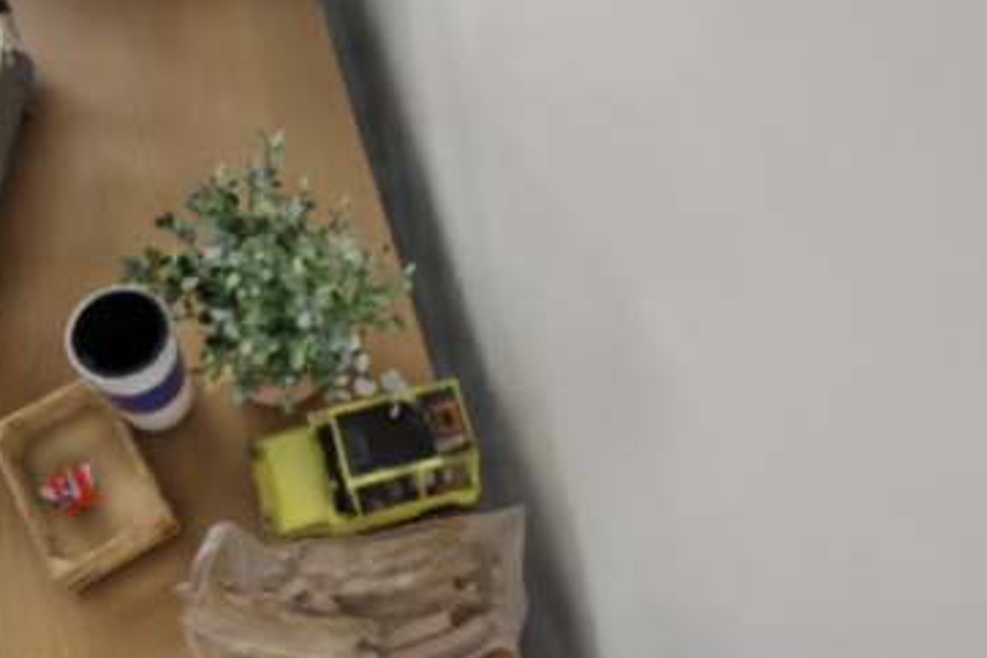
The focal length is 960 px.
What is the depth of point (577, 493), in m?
0.799
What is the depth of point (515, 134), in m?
0.734
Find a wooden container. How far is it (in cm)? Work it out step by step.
Position in the image: (44, 436)
Opposite edges: (38, 402), (122, 562)
Apparent size = √((122 - 38)² + (562 - 402)²) = 181 px
Real size ≈ 16.5 cm
Depth = focal length · real size / apparent size = 960 · 16.5 / 181 = 87.5 cm
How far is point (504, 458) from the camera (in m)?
1.046
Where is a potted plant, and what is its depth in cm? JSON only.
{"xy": [286, 333], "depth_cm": 82.2}
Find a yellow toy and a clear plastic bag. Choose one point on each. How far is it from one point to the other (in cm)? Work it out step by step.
Yellow toy: at (411, 455), depth ≈ 80.2 cm
Clear plastic bag: at (349, 596), depth ≈ 79.5 cm
Difference in the image plane ≈ 12.8 cm
Depth difference = 80.2 - 79.5 = 0.7 cm
Total distance = √(difference in the image plane² + depth difference²) = √(12.8² + 0.7²) = 12.8 cm
